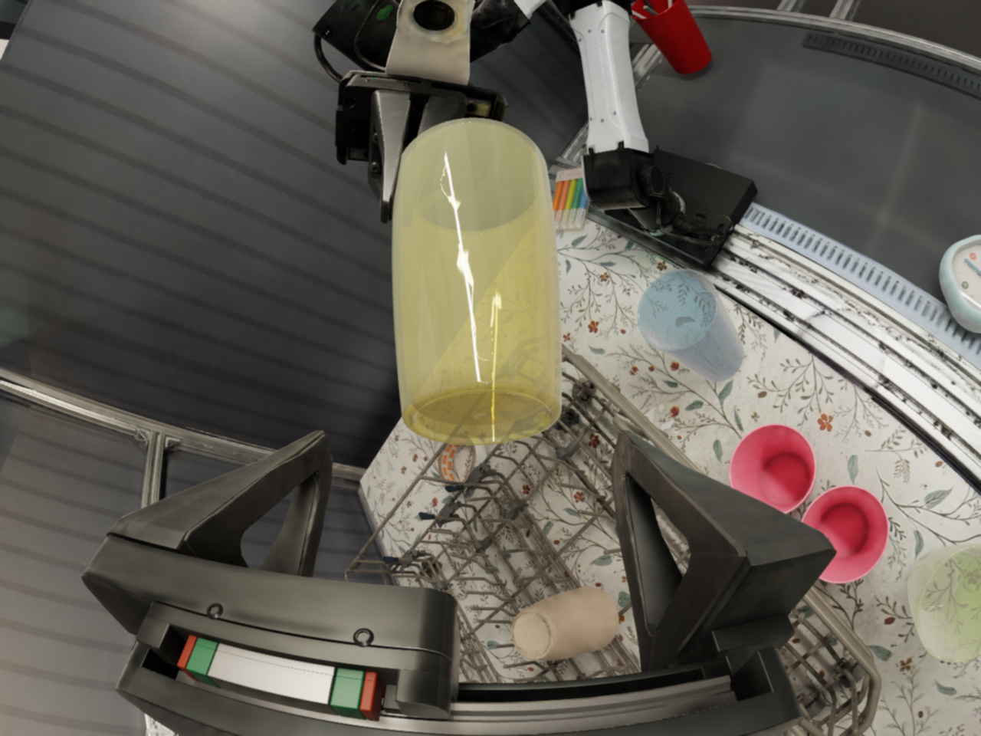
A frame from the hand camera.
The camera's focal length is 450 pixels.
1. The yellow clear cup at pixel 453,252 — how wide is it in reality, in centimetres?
around 6.8cm
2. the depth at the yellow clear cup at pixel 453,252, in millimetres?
around 162mm
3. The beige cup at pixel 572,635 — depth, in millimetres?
around 371mm
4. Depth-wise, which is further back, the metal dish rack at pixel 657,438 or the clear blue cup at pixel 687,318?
the clear blue cup
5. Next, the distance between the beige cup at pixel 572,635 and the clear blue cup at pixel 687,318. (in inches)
around 14.0in
